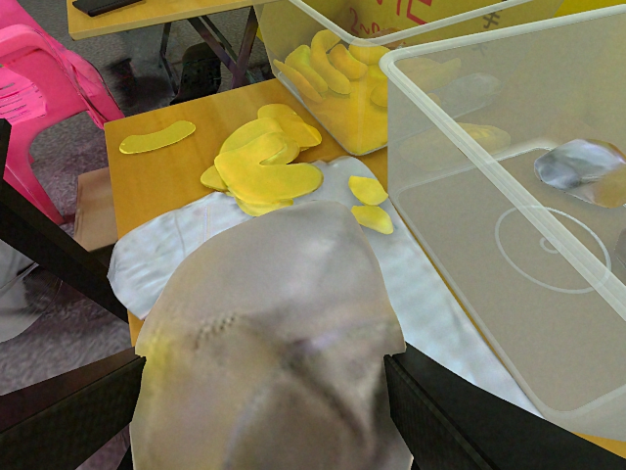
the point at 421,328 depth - 10 inches.
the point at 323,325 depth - 2 inches.
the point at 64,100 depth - 31 inches.
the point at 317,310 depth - 2 inches.
